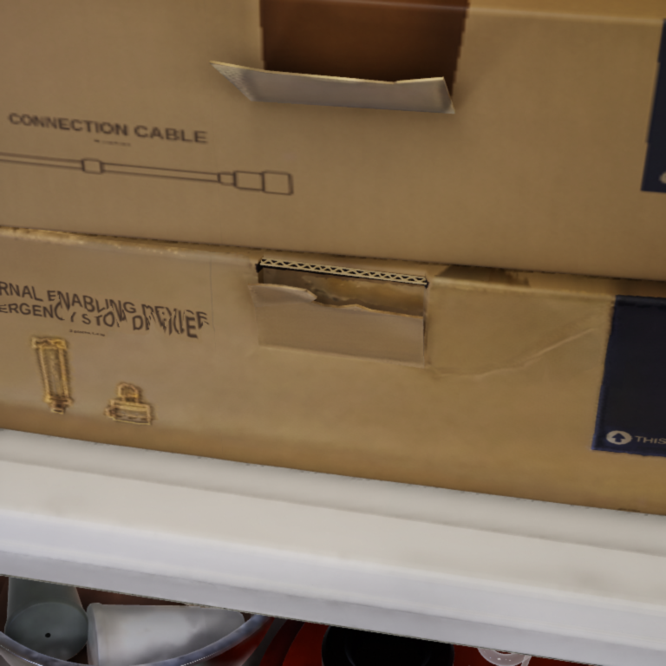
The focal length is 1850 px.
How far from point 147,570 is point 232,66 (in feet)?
0.696

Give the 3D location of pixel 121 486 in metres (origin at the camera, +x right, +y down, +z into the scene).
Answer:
(-0.078, 0.057, 0.686)

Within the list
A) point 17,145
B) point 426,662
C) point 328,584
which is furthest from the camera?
point 426,662

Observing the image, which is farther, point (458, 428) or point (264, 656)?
point (264, 656)

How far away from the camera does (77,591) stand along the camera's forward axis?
980mm

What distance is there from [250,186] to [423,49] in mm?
83

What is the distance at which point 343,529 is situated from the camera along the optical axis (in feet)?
2.201

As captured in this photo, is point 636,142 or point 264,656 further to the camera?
point 264,656

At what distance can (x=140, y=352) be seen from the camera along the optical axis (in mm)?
675

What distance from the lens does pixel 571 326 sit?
24.83 inches

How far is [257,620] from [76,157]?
349 mm

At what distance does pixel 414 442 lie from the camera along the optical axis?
0.684 metres

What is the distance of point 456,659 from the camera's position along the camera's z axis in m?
0.973

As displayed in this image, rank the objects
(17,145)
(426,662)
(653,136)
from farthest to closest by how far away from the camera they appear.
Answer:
1. (426,662)
2. (17,145)
3. (653,136)

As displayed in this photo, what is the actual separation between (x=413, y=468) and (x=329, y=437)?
0.034 m

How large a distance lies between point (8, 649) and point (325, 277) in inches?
13.38

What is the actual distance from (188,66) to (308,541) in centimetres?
18.2

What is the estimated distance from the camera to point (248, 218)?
2.058ft

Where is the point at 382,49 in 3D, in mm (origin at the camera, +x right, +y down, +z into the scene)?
(15, -87, 571)

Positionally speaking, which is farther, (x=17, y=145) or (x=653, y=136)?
(x=17, y=145)

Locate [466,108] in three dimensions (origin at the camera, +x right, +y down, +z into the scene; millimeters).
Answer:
(42, -71, 582)

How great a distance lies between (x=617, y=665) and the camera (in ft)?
2.201

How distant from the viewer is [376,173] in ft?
1.986
